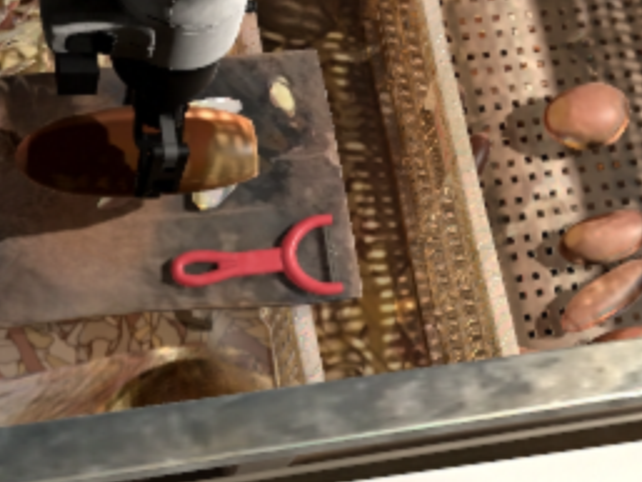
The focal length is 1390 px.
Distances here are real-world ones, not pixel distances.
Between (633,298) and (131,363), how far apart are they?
53.2 centimetres

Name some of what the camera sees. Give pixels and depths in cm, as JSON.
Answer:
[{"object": "sweet potato", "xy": [61, 158], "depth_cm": 102.6}]

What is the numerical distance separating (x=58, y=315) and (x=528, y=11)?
0.695m

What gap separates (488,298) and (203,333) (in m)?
0.246

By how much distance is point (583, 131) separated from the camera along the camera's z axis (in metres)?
1.444

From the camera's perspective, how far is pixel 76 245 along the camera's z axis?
3.688ft

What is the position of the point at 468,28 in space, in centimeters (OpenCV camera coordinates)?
(16.3, -23.5, 153.0)

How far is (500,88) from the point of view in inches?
59.58

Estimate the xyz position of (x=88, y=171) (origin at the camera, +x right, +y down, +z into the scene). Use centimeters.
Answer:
(-17.1, -5.2, 102.7)

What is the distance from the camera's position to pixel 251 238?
1.144 metres

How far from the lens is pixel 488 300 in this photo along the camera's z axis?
3.804ft

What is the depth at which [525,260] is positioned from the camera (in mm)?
1459

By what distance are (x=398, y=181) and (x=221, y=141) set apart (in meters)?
0.451

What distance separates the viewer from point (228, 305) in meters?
1.126

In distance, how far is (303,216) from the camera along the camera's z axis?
1.155 meters
